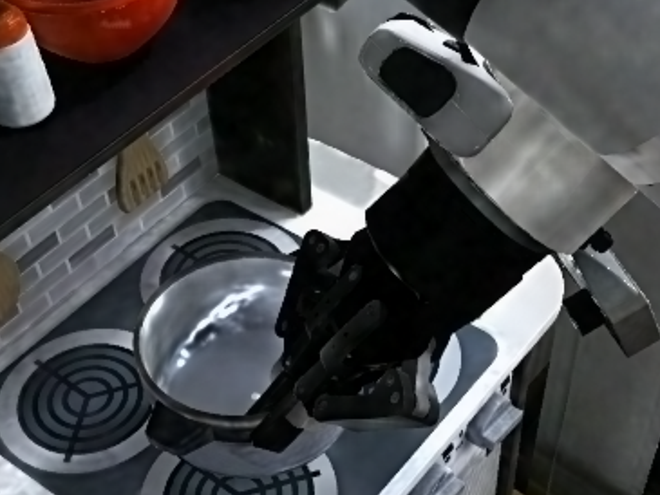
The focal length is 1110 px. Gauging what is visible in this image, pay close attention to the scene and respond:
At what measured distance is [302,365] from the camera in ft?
1.826

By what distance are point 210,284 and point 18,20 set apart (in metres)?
0.187

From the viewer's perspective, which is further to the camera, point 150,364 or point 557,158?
point 150,364

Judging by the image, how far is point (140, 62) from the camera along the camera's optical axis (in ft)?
1.996

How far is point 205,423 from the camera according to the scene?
566 mm

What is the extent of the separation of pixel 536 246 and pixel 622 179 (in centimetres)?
4.8

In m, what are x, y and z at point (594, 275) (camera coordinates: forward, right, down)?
(0.526, 0.125, 0.013)

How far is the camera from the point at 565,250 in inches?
19.11

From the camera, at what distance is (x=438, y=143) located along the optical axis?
496 millimetres

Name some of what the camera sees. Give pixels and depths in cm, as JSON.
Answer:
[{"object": "wooden slotted spatula", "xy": [140, 158], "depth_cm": 76.6}]

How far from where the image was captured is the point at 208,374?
65.8cm

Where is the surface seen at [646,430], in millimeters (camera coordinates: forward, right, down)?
(1195, 345, 200)

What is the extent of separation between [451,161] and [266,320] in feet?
0.761

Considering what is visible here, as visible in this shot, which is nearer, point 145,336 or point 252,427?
point 252,427

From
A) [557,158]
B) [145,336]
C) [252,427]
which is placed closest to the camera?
[557,158]

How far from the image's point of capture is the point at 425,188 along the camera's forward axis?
49.3 cm

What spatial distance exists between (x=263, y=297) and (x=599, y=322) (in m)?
0.215

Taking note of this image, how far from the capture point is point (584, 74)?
14.12 inches
